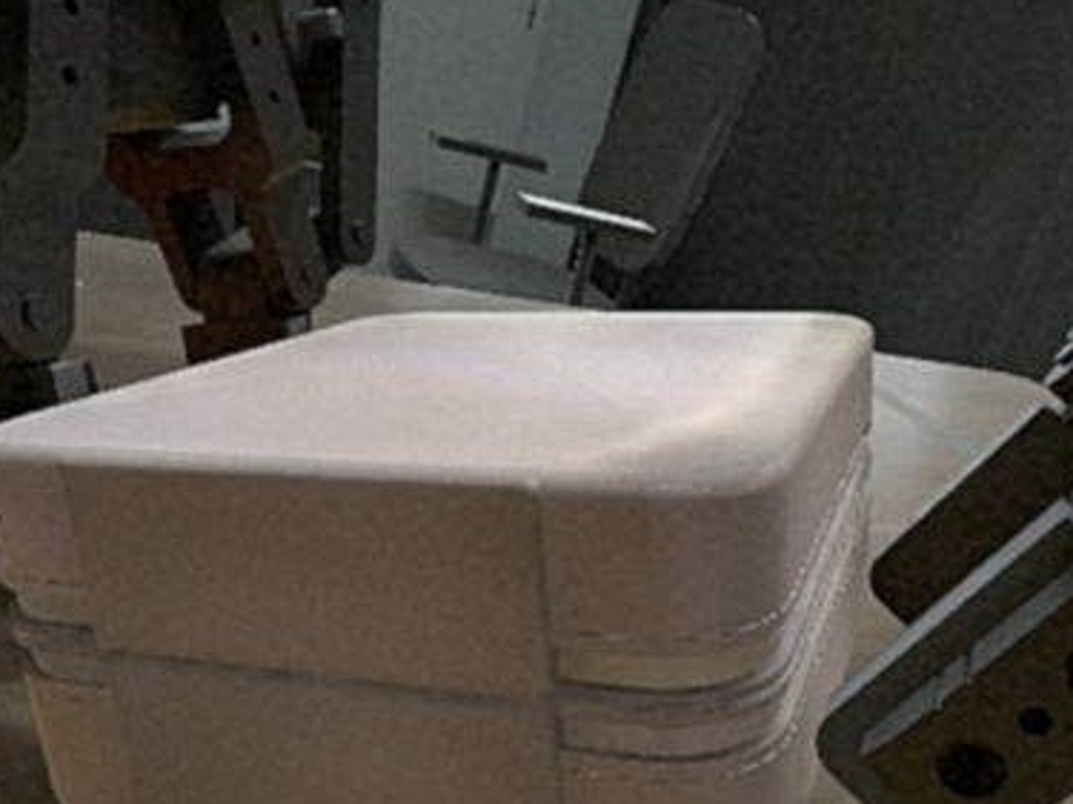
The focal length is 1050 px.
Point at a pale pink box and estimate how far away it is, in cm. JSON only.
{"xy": [530, 599], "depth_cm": 9.9}
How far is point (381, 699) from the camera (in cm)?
10.8
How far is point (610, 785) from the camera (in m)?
0.10
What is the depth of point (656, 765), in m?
0.10
